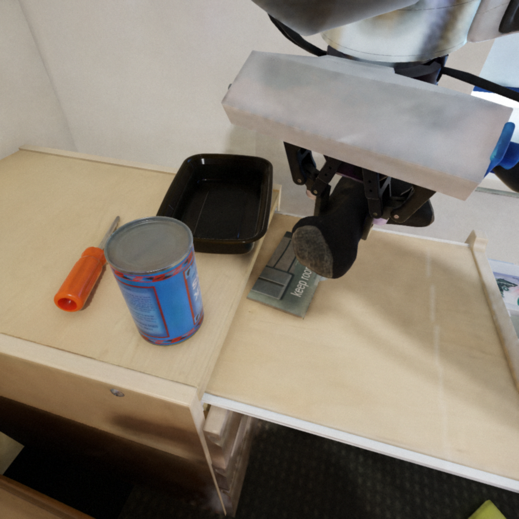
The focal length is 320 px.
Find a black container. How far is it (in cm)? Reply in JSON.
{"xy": [210, 184], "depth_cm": 55.1}
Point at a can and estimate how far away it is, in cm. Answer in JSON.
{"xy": [142, 277], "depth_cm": 25.4}
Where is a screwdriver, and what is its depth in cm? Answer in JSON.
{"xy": [72, 298], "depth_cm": 33.1}
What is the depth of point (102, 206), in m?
0.504
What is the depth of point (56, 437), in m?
0.590
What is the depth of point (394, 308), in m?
0.418
